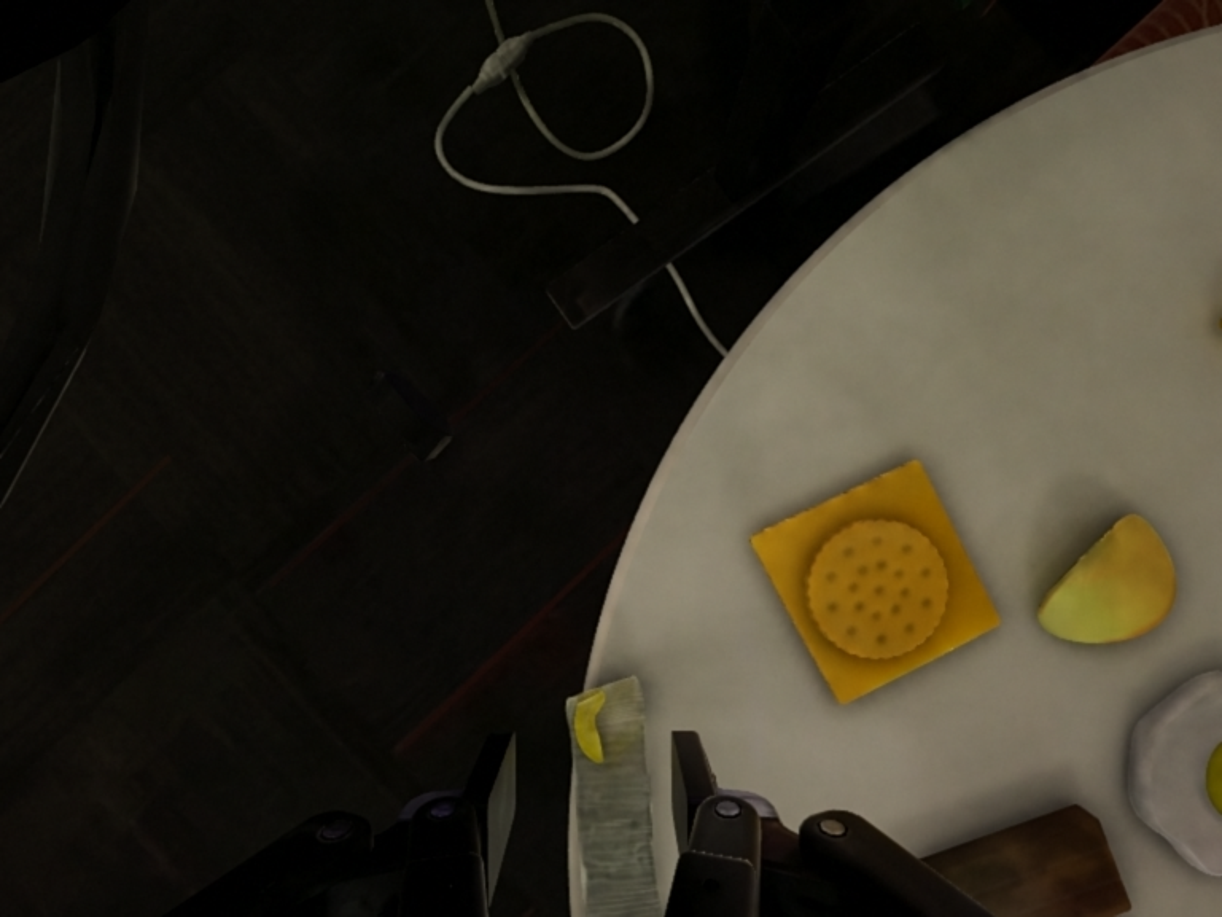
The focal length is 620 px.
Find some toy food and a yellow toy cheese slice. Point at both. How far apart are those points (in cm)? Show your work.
Toy food: pixel (1116, 573), depth ≈ 20.4 cm
Yellow toy cheese slice: pixel (782, 550), depth ≈ 21.3 cm
Gap across the image ≈ 10.8 cm
Depth gap = 21.3 - 20.4 = 0.9 cm
Total distance = √(gap across the image² + depth gap²) = √(10.8² + 0.9²) = 10.8 cm
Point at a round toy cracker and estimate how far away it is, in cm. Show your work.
Location: (848, 599)
Opposite edges: (826, 638), (925, 538)
Size in the image = √((925 - 826)² + (638 - 538)²) = 141 px
Actual size ≈ 4.8 cm
Depth = focal length × actual size / size in the image = 620 × 4.8 / 141 = 21.1 cm
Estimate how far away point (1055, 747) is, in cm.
21.4
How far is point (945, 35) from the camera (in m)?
0.950
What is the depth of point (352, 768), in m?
0.937
